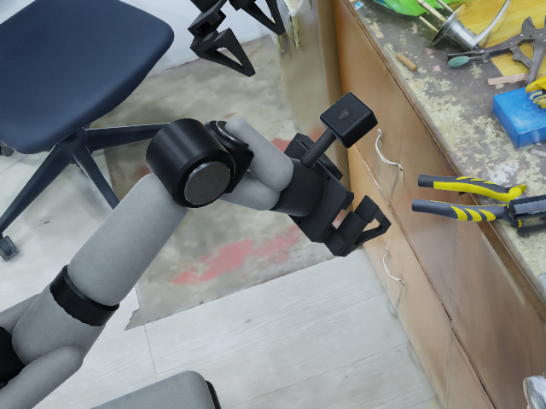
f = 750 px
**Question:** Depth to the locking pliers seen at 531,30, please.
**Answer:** about 1.122 m

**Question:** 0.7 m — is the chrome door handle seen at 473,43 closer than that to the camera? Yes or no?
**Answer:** no

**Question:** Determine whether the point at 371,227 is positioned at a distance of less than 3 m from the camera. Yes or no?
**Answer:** yes

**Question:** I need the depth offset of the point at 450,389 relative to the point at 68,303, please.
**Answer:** about 0.777 m

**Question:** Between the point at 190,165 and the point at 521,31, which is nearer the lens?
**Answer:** the point at 190,165

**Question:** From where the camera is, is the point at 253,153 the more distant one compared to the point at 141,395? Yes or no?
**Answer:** no

